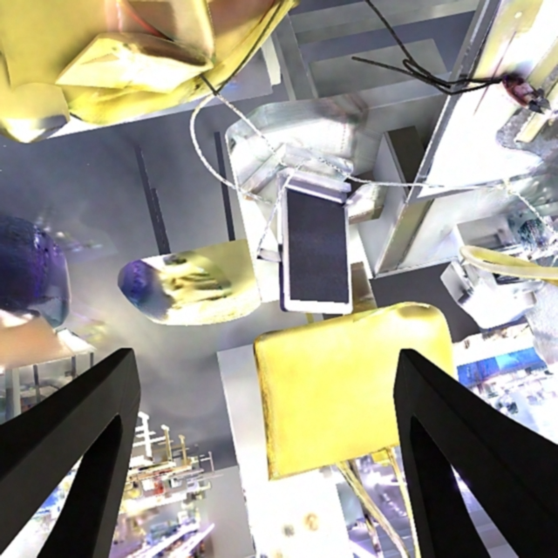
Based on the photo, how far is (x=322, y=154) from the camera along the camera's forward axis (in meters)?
0.845

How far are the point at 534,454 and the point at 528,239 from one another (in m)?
0.920

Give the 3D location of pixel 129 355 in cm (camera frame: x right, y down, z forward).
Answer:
(-3.2, 1.6, 11.0)

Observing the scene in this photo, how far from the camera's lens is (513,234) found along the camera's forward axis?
937 mm

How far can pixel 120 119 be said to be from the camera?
786 millimetres

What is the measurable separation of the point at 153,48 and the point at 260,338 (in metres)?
0.646

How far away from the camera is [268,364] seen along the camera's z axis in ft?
3.611

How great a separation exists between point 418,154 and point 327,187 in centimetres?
15.4

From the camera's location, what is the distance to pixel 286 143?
800mm

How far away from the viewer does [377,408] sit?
3.519 ft

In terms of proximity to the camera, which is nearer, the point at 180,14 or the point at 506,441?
the point at 506,441

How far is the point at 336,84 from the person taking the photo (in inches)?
51.17

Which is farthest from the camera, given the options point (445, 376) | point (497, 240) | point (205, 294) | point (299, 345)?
point (205, 294)

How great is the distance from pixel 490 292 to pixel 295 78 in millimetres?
658

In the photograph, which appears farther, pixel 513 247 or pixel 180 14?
pixel 513 247

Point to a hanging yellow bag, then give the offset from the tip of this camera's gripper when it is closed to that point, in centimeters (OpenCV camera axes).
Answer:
[344, 377], offset (13.8, 18.3, 94.4)

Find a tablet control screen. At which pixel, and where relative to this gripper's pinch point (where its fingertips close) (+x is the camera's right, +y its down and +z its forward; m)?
(321, 289), offset (0.071, -0.005, 0.712)

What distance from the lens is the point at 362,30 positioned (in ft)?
4.345

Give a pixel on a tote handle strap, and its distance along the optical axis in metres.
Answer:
(517,268), 0.451 metres

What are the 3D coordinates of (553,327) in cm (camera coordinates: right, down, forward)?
(58.3, 10.3, 109.6)
